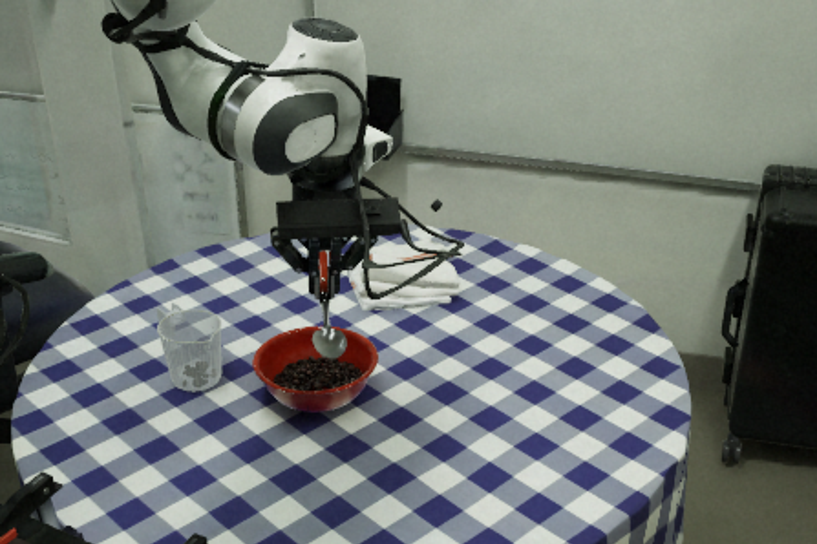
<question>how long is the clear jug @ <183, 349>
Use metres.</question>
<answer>0.11</answer>
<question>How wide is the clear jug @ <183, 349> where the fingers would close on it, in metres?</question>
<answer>0.07</answer>
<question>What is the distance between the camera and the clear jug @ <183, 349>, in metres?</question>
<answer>1.46</answer>
